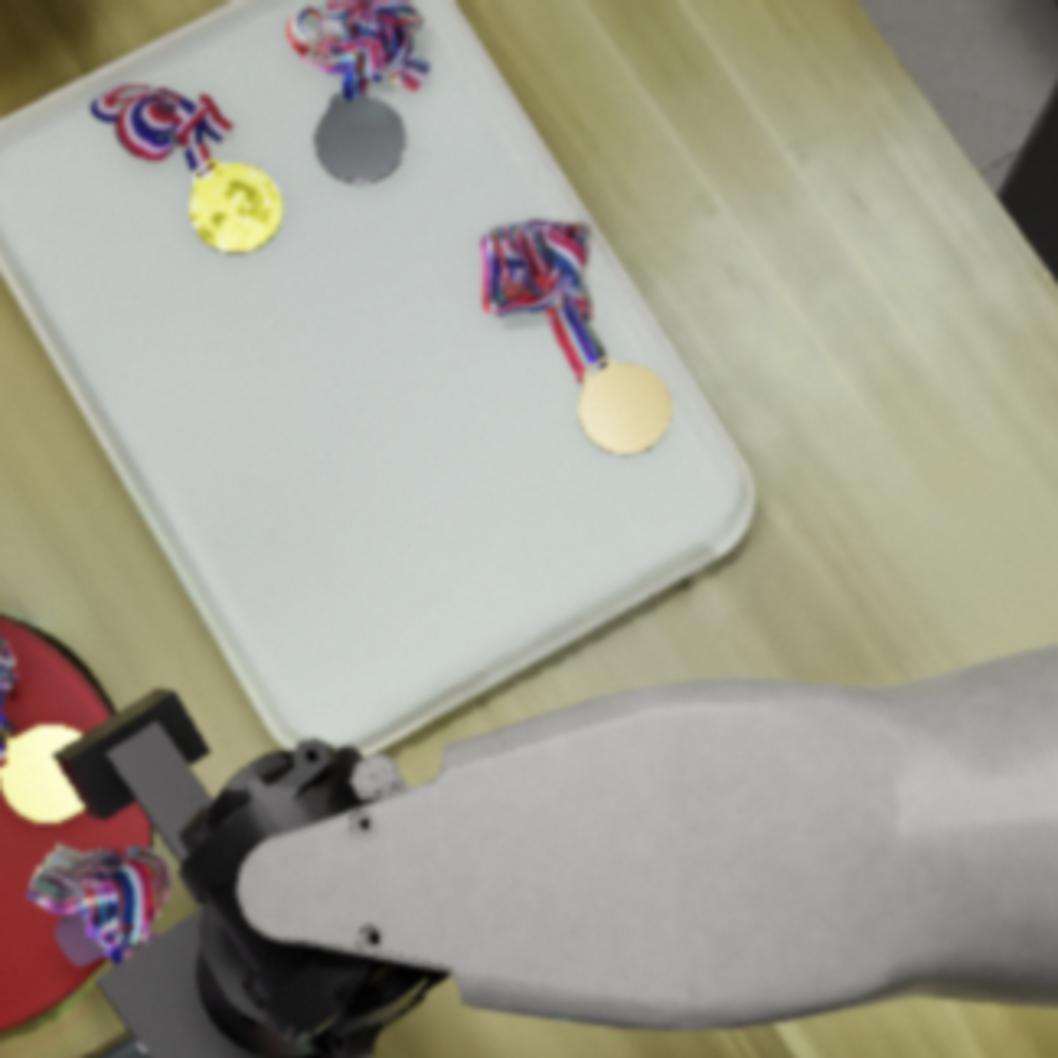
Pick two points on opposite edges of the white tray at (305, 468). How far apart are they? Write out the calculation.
Actual size ≈ 31.7 cm
Opposite edges: (175, 29), (541, 657)
Size in pixels = √((541 − 175)² + (657 − 29)²) = 727 px
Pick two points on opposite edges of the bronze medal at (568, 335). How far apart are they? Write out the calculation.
Actual size ≈ 10.9 cm
Opposite edges: (514, 222), (627, 456)
Size in pixels = √((627 − 514)² + (456 − 222)²) = 260 px
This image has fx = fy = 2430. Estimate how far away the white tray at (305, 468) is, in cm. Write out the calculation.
Distance from the camera = focal length × actual size ÷ size in pixels = 2430 × 31.7 ÷ 727 = 106.0 cm
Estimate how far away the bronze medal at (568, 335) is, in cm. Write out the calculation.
Distance from the camera = focal length × actual size ÷ size in pixels = 2430 × 10.9 ÷ 260 = 101.9 cm
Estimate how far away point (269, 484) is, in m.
1.011
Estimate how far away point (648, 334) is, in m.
1.024
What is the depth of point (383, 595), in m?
1.002
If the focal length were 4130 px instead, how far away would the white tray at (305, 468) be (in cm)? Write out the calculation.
Distance from the camera = focal length × actual size ÷ size in pixels = 4130 × 31.7 ÷ 727 = 180.1 cm
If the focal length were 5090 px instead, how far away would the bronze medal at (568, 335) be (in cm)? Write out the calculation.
Distance from the camera = focal length × actual size ÷ size in pixels = 5090 × 10.9 ÷ 260 = 213.4 cm
